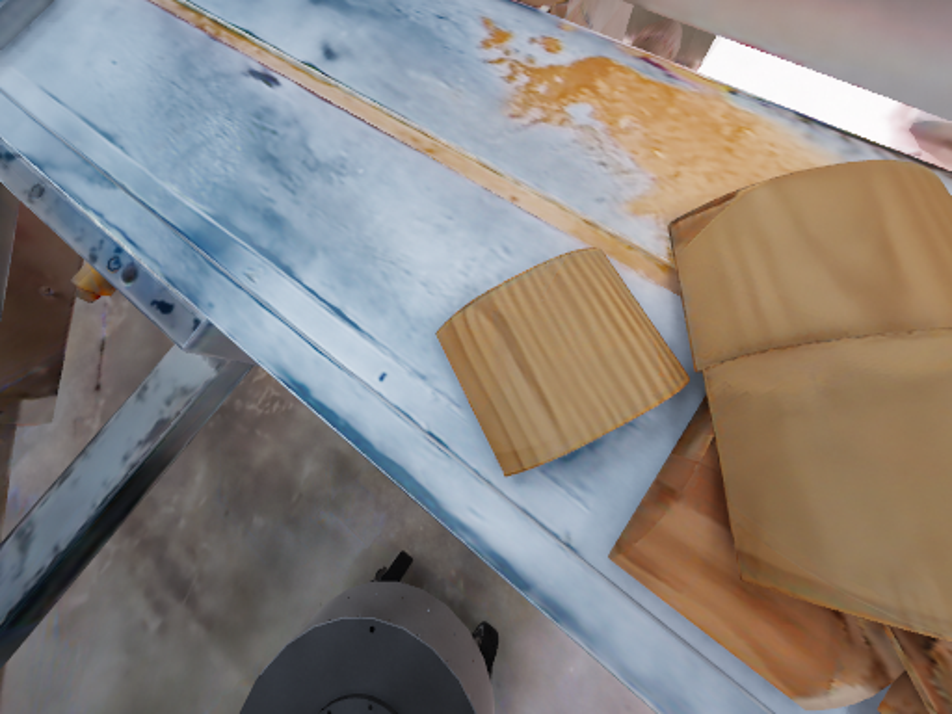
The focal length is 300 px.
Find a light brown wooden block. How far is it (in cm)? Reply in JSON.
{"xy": [558, 335], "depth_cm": 16.5}
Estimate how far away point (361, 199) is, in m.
0.23
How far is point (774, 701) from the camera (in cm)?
14.7
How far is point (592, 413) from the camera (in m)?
0.15
